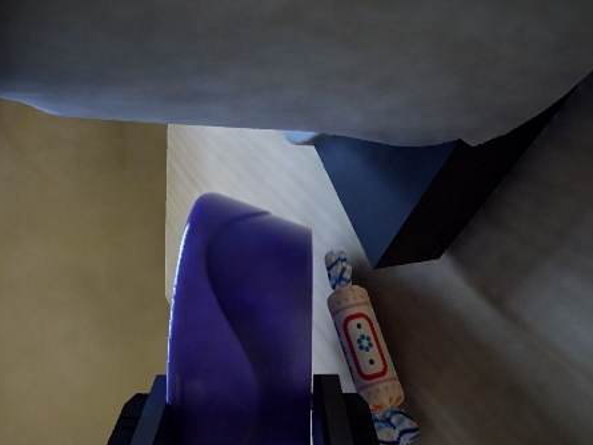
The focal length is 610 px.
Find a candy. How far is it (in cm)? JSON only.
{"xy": [355, 321], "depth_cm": 20.0}
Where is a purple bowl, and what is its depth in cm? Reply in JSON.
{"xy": [224, 303], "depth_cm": 15.8}
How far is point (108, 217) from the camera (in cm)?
67.4
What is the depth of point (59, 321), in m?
0.693
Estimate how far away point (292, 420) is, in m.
0.159
